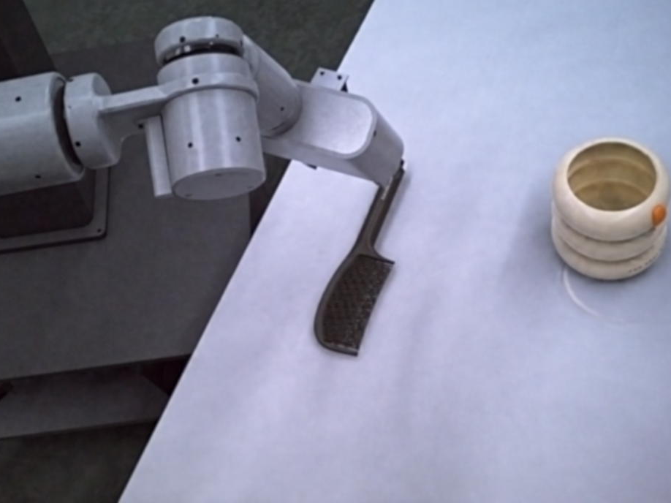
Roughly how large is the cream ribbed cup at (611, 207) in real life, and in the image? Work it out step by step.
True span ≈ 12.8 cm
Edge pixels: (611, 137), (611, 279)
Span in pixels = 279 - 137 = 142 px
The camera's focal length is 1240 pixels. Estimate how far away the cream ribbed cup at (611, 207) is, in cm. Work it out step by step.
Depth = focal length · true span / span in pixels = 1240 · 12.8 / 142 = 111.8 cm
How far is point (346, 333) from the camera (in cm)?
114.6
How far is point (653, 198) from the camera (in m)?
1.072
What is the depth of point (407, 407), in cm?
109.9
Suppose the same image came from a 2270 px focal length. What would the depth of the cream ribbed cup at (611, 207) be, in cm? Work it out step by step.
Depth = focal length · true span / span in pixels = 2270 · 12.8 / 142 = 204.6 cm
